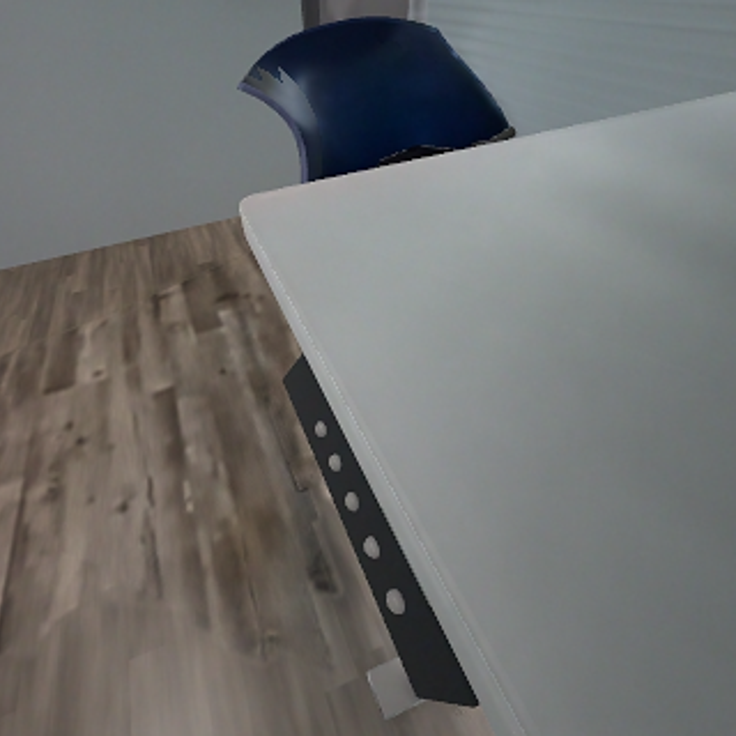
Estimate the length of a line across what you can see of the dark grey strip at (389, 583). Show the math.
Physical size: about 13.9 cm
Opposite edges: (285, 374), (449, 703)
Size in the image = sqrt((449 - 285)^2 + (703 - 374)^2) = 368 px
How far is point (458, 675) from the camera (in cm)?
10.6
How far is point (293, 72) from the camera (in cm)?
68.0
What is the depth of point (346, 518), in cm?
15.8
